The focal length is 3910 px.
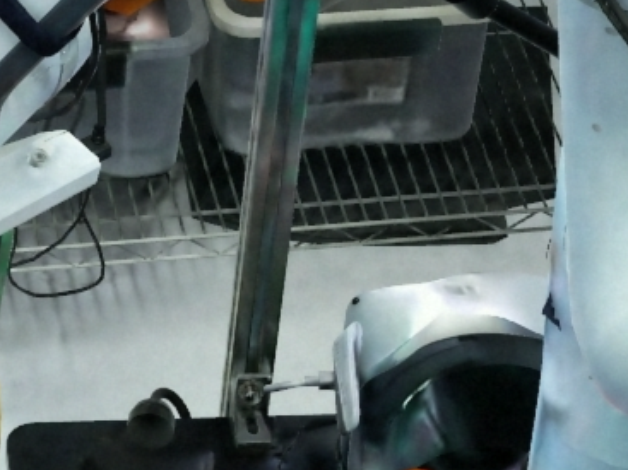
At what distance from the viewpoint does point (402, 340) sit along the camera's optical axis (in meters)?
2.54

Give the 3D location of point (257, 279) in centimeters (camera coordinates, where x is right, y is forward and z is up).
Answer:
(-3.7, 259.1, -2.9)

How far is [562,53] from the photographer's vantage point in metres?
2.12

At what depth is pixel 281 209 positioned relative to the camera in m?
2.54

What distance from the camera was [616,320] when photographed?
210.9cm

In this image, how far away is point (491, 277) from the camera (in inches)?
102.10

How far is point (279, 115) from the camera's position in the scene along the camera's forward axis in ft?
8.20

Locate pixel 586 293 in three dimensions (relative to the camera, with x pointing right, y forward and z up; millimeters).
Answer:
(148, 2134, -32)

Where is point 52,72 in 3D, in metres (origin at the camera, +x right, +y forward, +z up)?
(-0.150, 2.241, 0.093)

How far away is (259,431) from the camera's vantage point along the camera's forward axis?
2.63 m

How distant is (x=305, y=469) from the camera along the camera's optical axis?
8.591ft

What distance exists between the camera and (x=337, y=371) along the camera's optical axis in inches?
99.20
